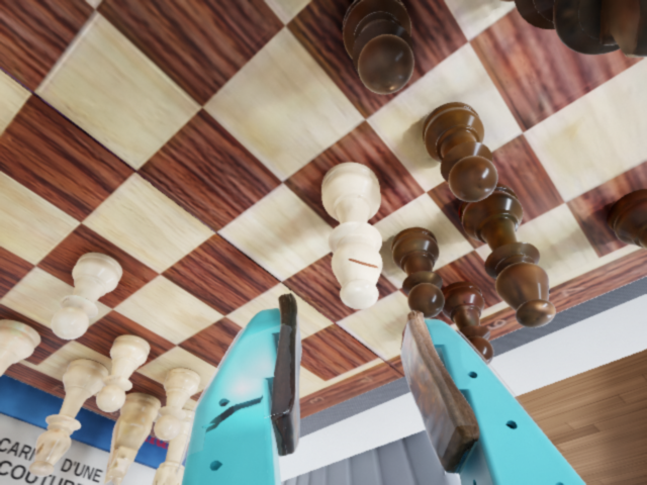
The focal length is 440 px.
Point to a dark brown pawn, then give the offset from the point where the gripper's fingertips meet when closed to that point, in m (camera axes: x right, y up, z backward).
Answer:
[467, 166], offset (0.030, 0.031, 0.000)

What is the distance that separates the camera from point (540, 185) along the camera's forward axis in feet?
0.420

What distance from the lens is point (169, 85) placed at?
0.110m

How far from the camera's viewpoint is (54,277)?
15.6 centimetres

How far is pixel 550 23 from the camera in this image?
0.072 meters

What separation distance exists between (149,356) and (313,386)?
0.075m

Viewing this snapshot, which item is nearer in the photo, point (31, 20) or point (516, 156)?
point (31, 20)

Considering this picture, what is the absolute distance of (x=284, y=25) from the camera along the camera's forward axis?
0.328 feet

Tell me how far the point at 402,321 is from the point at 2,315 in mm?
157

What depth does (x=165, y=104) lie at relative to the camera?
11.3 cm

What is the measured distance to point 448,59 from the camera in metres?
0.105

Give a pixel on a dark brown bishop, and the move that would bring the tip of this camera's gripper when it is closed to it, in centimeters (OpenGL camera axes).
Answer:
(524, 285), offset (4.6, 0.5, -0.8)

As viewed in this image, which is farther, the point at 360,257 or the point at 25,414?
the point at 25,414

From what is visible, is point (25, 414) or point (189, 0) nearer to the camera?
point (189, 0)

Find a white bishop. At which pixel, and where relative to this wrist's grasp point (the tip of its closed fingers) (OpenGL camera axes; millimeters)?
(357, 194), offset (8, 28, -22)

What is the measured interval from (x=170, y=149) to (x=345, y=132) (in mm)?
49

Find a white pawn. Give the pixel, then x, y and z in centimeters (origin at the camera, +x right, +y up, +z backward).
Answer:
[133,353], at (-7.6, -4.4, -17.4)

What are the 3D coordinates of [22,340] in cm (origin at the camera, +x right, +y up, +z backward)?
(-11.8, -3.8, -17.1)

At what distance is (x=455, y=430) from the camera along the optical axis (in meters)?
0.069

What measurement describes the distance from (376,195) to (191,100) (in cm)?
5.5

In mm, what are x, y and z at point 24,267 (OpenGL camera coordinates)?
(-105, -9, -153)
